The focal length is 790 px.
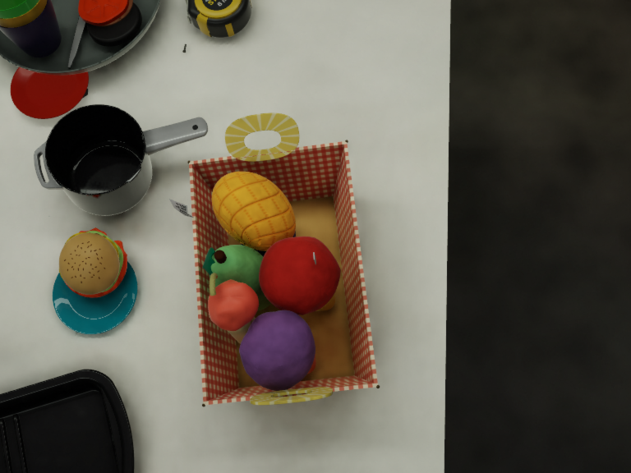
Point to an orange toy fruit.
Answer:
(232, 204)

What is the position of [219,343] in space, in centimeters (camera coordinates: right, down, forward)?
(-10.2, 11.5, 84.1)

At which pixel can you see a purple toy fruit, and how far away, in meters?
(287,353), 0.758 meters

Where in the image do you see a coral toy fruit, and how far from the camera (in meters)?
(224,311), 0.758 meters

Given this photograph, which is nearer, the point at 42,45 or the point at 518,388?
the point at 42,45

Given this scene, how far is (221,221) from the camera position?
81.4cm

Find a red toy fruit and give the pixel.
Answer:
[297, 271]

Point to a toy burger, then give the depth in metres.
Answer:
(98, 262), 0.863 metres

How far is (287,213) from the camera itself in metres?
0.814

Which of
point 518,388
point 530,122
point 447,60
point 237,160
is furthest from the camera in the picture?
point 530,122

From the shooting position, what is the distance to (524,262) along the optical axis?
65.06 inches

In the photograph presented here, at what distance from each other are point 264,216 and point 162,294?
0.195m

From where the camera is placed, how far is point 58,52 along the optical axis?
39.87 inches

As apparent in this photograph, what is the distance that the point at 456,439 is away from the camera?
1.557 m

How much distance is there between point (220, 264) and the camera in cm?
78.3

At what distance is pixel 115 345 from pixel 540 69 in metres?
1.245

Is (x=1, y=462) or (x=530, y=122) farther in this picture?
(x=530, y=122)

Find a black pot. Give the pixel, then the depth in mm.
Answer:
[94,153], 968 mm

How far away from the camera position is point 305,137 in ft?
3.158

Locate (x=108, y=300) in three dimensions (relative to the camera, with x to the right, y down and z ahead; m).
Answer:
(-0.242, 0.076, 0.916)

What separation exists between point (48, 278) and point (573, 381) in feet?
3.518

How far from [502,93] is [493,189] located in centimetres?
22.9

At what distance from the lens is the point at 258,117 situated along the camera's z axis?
839 millimetres
